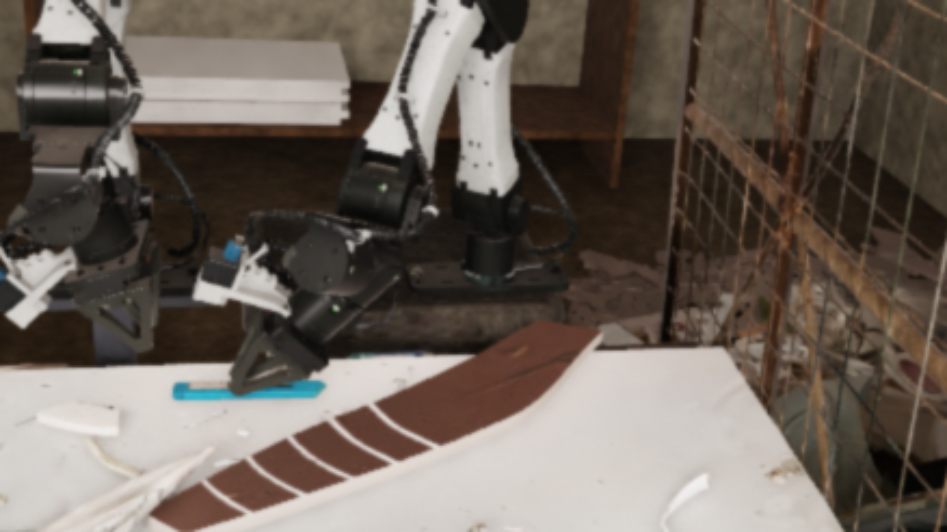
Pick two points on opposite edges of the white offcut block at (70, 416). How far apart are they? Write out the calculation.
True size ≈ 7.7 cm
Opposite edges: (39, 411), (118, 424)
Size in the image = √((118 − 39)² + (424 − 411)²) = 80 px
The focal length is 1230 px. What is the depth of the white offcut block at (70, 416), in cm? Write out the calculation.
Depth = focal length × true size / size in the image = 1230 × 7.7 / 80 = 118.4 cm
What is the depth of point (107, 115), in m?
1.07
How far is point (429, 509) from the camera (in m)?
1.10
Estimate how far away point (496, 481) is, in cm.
114.8
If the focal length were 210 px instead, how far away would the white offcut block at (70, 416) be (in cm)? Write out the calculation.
Depth = focal length × true size / size in the image = 210 × 7.7 / 80 = 20.2 cm
